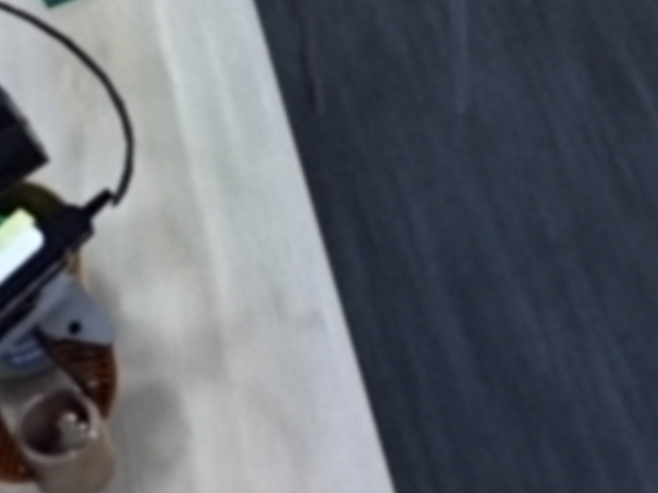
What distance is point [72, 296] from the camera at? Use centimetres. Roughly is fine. ~108 cm.
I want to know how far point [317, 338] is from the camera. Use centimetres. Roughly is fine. ~125 cm.
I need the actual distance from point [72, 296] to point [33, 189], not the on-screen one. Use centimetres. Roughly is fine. ~19 cm.
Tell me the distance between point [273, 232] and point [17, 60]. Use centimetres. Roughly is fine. ~32 cm.
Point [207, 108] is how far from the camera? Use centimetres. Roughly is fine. ~141 cm.
